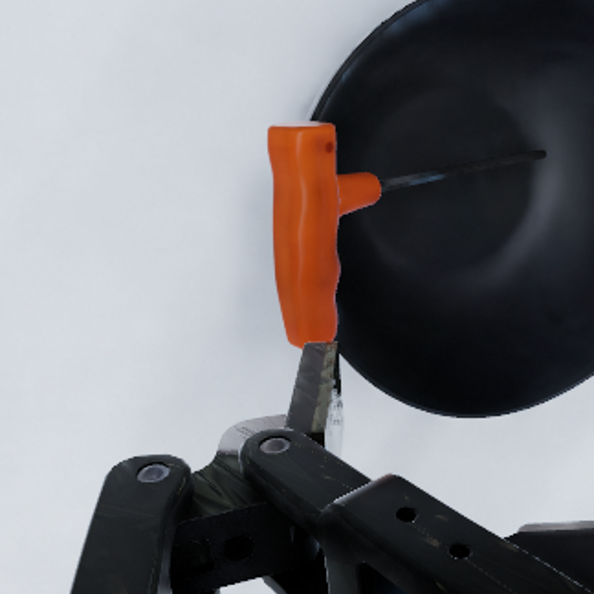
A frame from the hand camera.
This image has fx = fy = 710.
depth from camera for the surface at column 15, row 186
In cm, please. Leave out the unit.
26.3
Looking at this photo, what's the depth of the surface at column 435, row 241? In cm, please. Leave out the unit.
31.2
Compared with the surface at column 94, row 184, is the orange hex key located at column 301, row 263 closer to the camera?
yes
the camera and the surface at column 250, row 94 more than 50 cm apart?
no
Estimate depth: the surface at column 46, row 61. In cm, please. Leave out the unit.
25.2
